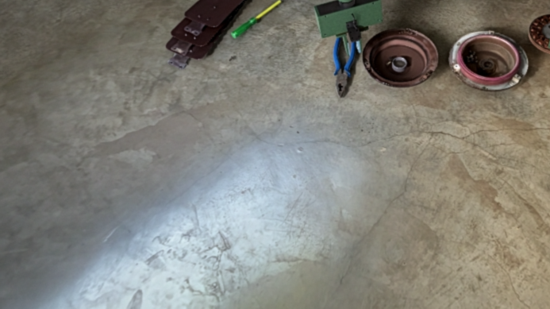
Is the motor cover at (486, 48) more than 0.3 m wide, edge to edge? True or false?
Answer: false
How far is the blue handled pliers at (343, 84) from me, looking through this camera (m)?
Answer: 1.46 m
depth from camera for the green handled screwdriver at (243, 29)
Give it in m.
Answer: 1.61 m
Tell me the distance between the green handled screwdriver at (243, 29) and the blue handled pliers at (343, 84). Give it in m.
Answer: 0.34 m
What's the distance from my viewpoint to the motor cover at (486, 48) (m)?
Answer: 1.50 m
